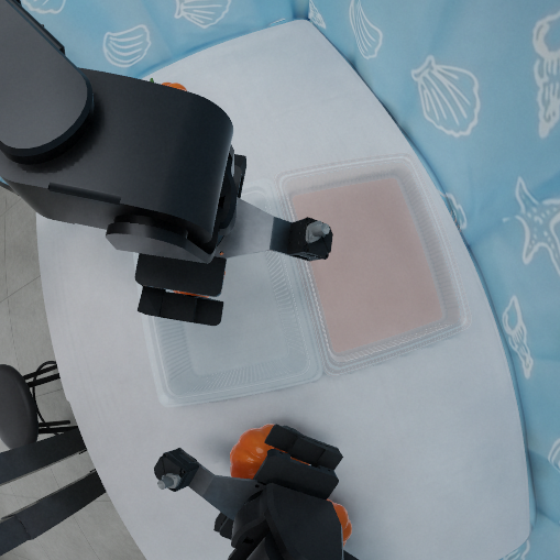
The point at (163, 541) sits 304 millimetres from the camera.
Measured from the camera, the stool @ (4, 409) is 637 millimetres away.
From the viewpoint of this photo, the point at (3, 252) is 1277 millimetres away.
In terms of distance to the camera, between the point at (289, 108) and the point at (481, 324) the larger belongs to the point at (289, 108).
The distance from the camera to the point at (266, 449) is 267 millimetres.
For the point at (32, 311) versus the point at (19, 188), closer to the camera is the point at (19, 188).
